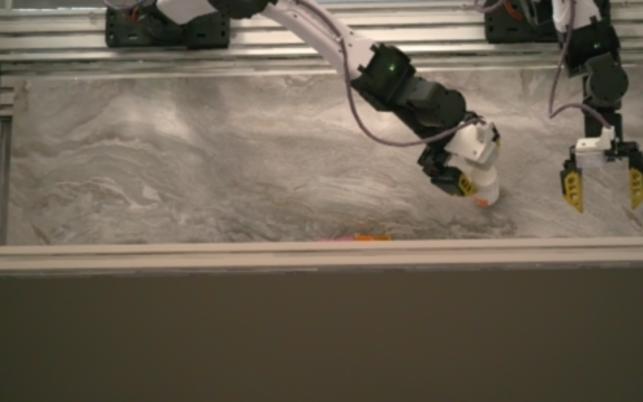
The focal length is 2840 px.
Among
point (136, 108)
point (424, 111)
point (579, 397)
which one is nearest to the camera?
point (579, 397)

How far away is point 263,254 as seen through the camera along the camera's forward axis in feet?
11.014

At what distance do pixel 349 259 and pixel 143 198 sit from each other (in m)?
1.179

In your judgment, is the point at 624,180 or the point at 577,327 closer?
the point at 577,327

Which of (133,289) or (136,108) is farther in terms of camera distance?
(136,108)

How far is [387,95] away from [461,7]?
39.5cm

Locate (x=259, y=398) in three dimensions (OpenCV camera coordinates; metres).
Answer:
(-0.083, 0.264, 3.783)

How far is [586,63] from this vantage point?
4.138 metres

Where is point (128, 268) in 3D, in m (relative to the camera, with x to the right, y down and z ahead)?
(-0.229, 0.080, 3.357)

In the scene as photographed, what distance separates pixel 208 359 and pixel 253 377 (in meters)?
0.092

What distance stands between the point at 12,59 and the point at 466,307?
1372 mm

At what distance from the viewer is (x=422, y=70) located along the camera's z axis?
453.9 centimetres

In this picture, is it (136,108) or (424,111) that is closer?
(424,111)

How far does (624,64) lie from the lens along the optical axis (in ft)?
14.822

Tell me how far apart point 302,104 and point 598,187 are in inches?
19.25

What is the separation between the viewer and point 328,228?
4.430 m

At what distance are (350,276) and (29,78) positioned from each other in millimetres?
1372

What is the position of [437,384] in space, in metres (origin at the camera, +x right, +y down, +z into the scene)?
(0.153, 0.241, 3.720)

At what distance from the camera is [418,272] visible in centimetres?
332.8

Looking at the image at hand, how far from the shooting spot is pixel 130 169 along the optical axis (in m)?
4.492

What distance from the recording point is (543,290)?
338.3cm

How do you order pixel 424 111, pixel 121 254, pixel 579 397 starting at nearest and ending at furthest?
1. pixel 121 254
2. pixel 579 397
3. pixel 424 111

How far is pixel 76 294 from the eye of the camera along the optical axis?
3.409 m
